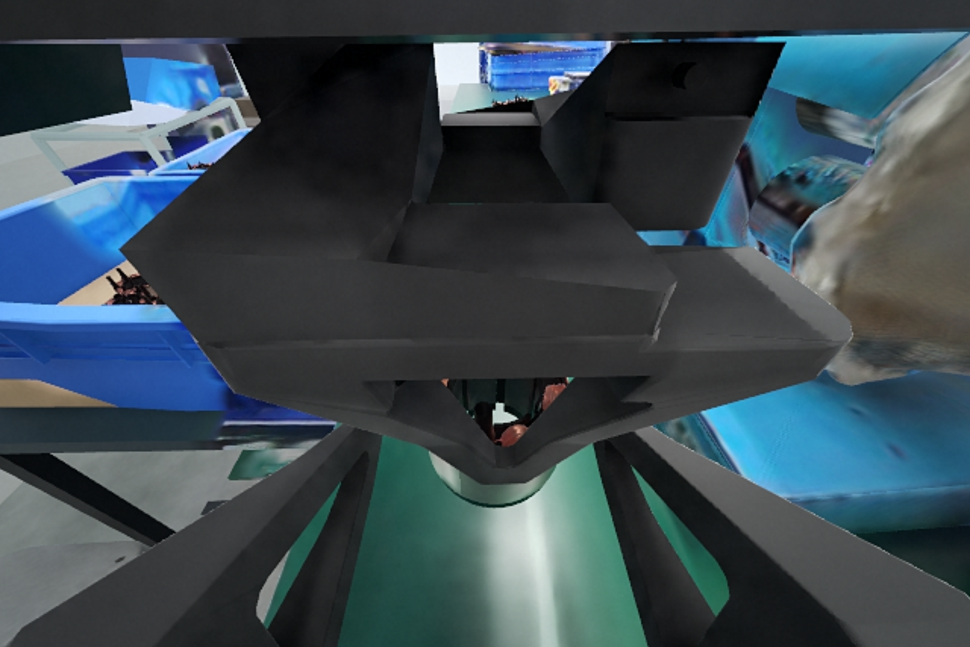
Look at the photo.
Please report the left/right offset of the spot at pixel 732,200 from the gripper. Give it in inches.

Estimate: 5.1 inches to the right.

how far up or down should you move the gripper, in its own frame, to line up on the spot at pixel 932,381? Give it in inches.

Shift 0.9 inches down.

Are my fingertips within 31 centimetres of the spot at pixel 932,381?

yes

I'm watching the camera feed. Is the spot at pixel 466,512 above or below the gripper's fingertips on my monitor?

In the frame, the spot at pixel 466,512 is below the gripper's fingertips.

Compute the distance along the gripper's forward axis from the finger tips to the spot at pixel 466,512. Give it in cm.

Close to 1.9 centimetres.

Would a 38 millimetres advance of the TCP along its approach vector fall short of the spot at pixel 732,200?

yes

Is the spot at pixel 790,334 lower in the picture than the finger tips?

No.

